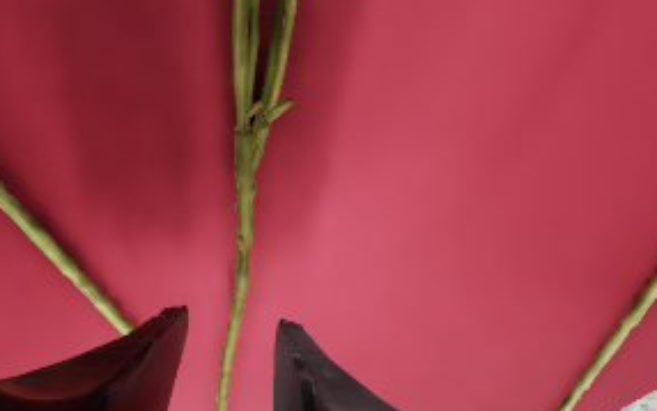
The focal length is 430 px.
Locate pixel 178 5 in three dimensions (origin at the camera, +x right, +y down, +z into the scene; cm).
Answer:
(-4.5, -5.4, 12.7)

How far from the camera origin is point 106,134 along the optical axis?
13.7 centimetres

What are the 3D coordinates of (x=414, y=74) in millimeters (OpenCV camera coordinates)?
(22, -37, 149)

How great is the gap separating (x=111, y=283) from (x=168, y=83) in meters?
0.09

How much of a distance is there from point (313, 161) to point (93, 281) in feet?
0.34

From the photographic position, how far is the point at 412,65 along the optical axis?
0.15 m

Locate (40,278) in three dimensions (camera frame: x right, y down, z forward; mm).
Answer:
(-122, 31, 155)

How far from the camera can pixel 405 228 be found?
0.574ft

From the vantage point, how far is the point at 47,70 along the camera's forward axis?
126 millimetres

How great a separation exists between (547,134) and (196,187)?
0.12m

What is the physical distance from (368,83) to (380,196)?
0.131 feet

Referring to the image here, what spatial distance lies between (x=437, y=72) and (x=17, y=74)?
0.13 m

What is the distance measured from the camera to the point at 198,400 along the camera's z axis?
20.5cm

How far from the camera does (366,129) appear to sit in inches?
6.08

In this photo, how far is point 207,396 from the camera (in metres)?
0.20

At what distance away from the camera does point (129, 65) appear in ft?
0.43

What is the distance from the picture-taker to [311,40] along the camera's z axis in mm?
139
